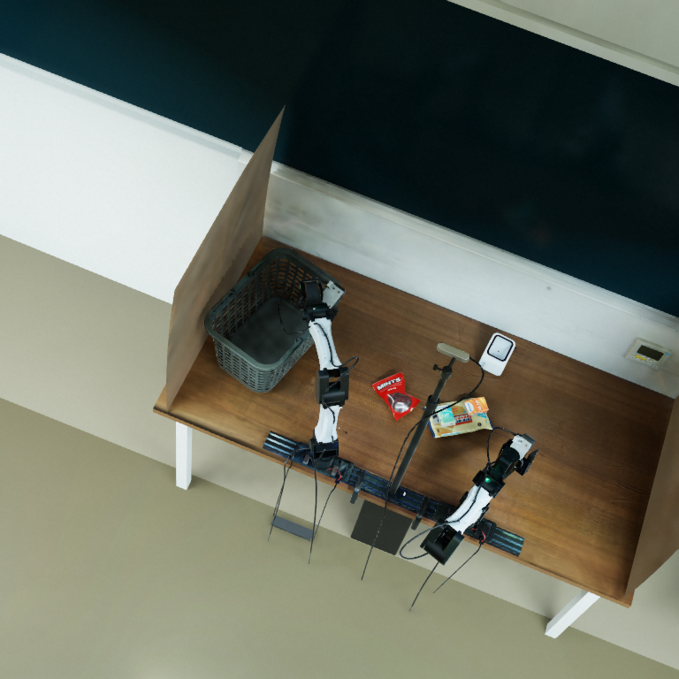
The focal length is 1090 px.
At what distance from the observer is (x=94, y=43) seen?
357.6cm

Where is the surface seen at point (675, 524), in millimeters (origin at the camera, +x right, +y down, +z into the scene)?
(996, 550, 3223)

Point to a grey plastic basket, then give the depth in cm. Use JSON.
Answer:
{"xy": [264, 336], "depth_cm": 376.3}

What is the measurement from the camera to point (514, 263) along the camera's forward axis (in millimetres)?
3636

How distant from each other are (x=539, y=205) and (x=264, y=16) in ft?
3.351

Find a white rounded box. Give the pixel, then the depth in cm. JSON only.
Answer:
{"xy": [496, 358], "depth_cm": 379.3}

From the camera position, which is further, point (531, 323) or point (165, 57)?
point (531, 323)

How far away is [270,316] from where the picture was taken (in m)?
3.808

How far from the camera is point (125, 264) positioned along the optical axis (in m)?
4.563

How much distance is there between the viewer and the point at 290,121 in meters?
3.522

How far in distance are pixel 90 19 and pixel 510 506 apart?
6.853 feet

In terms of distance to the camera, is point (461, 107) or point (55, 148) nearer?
point (461, 107)

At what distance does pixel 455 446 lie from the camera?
3.670 meters

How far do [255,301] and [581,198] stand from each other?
45.38 inches

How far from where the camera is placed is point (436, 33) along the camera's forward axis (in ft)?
9.868

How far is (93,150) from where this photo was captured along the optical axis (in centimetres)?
399.4

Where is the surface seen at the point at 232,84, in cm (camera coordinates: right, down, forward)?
(-34.2, -81.9, 348.3)

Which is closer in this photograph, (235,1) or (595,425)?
(235,1)

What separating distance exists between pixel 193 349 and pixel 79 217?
3.593 feet
